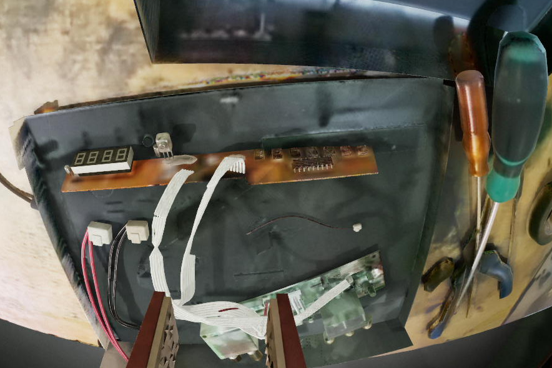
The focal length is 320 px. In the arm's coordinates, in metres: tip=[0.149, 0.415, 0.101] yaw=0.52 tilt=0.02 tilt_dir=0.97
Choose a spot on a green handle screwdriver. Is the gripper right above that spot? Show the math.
Green handle screwdriver: at (517, 97)
Going straight down, the gripper lands at: (226, 183)
Offset right in the image ≈ 0.169 m
Offset up in the image ≈ 0.067 m
Image right, in the arm's axes = (cos(yaw), sin(yaw)) = (cos(0.52), sin(0.52)) = (0.868, 0.497)
Image up, in the arm's axes = (-sin(yaw), cos(yaw)) = (-0.497, 0.868)
Move = offset right · image right + offset up · image up = 0.169 · (0.868, 0.497) + 0.067 · (-0.497, 0.868) = (0.113, 0.142) m
Target = tip + move = (0.149, 0.415) + (0.113, 0.142) = (0.262, 0.557) m
Distance to move = √(0.113² + 0.142²) = 0.181 m
Lined up (within 0.02 m)? 0.181 ≥ 0.02, so no
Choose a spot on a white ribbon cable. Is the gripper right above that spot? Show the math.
White ribbon cable: at (155, 275)
Going straight down, the gripper lands at: (226, 183)
Offset right in the image ≈ -0.030 m
Offset up in the image ≈ -0.015 m
Image right, in the arm's axes = (cos(yaw), sin(yaw)) = (cos(0.52), sin(0.52)) = (0.868, 0.497)
Image up, in the arm's axes = (-sin(yaw), cos(yaw)) = (-0.497, 0.868)
Move = offset right · image right + offset up · image up = -0.030 · (0.868, 0.497) + (-0.015) · (-0.497, 0.868) = (-0.019, -0.028) m
Target = tip + move = (0.149, 0.415) + (-0.019, -0.028) = (0.130, 0.387) m
Distance to move = √((-0.019)² + (-0.028)²) = 0.034 m
Lined up (within 0.02 m)? 0.034 ≥ 0.02, so no
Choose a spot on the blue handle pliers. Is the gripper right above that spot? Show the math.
Blue handle pliers: at (436, 330)
Going straight down, the gripper lands at: (226, 183)
Offset right in the image ≈ 0.212 m
Offset up in the image ≈ -0.178 m
Image right, in the arm's axes = (cos(yaw), sin(yaw)) = (cos(0.52), sin(0.52)) = (0.868, 0.497)
Image up, in the arm's axes = (-sin(yaw), cos(yaw)) = (-0.497, 0.868)
Move = offset right · image right + offset up · image up = 0.212 · (0.868, 0.497) + (-0.178) · (-0.497, 0.868) = (0.272, -0.049) m
Target = tip + move = (0.149, 0.415) + (0.272, -0.049) = (0.421, 0.366) m
Distance to move = √(0.272² + (-0.049)²) = 0.276 m
Lined up (within 0.02 m)? 0.276 ≥ 0.02, so no
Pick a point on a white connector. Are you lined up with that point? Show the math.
White connector: at (137, 235)
Going straight down, the gripper lands at: (226, 183)
Offset right in the image ≈ -0.057 m
Offset up in the image ≈ -0.034 m
Image right, in the arm's axes = (cos(yaw), sin(yaw)) = (cos(0.52), sin(0.52)) = (0.868, 0.497)
Image up, in the arm's axes = (-sin(yaw), cos(yaw)) = (-0.497, 0.868)
Move = offset right · image right + offset up · image up = -0.057 · (0.868, 0.497) + (-0.034) · (-0.497, 0.868) = (-0.033, -0.058) m
Target = tip + move = (0.149, 0.415) + (-0.033, -0.058) = (0.116, 0.357) m
Distance to move = √((-0.033)² + (-0.058)²) = 0.067 m
Lined up (within 0.02 m)? 0.067 ≥ 0.02, so no
